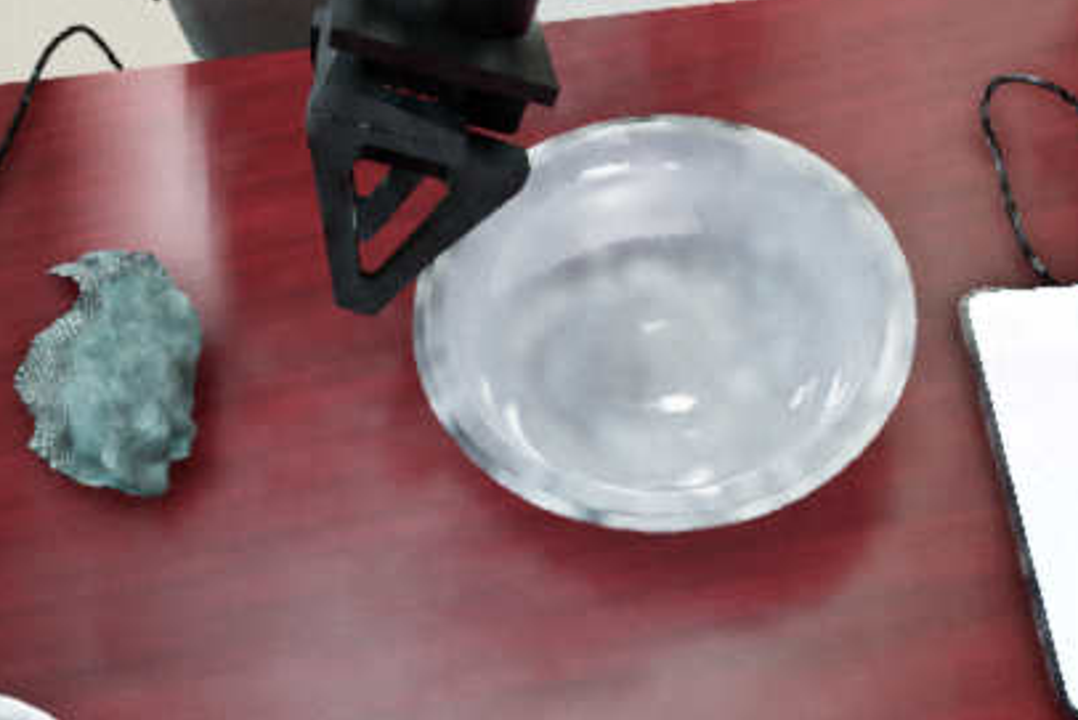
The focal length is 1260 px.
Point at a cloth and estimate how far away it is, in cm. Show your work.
Position in the image: (102, 362)
Opposite edges: (21, 365), (195, 376)
Size in pixels = √((195 − 21)² + (376 − 365)²) = 174 px
Actual size ≈ 8.1 cm
Distance from the camera = focal length × actual size ÷ size in pixels = 1260 × 8.1 ÷ 174 = 58.7 cm
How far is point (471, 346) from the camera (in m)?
0.510
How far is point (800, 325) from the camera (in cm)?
50.8
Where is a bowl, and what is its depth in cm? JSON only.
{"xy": [420, 293], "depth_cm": 51.0}
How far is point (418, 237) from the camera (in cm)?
39.4
